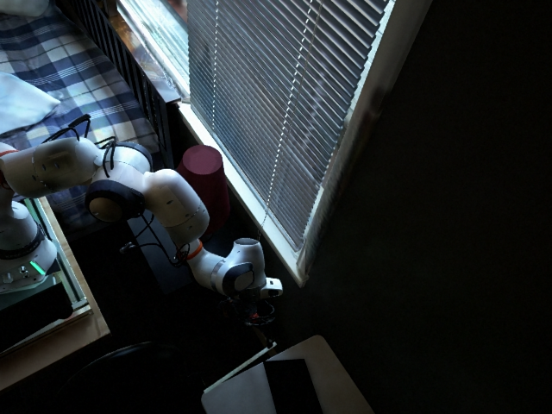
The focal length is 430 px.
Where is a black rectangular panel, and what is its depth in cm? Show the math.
Location: (293, 373)
Edges: (271, 393), (312, 382)
Span in the image = √((312 − 271)² + (393 − 382)²) = 42 px
Physical span ≈ 12.7 cm
Depth = focal length × physical span / span in the image = 430 × 12.7 / 42 = 130.0 cm
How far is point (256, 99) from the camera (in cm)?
115.8
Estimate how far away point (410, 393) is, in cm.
107.1
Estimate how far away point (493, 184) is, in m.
0.633
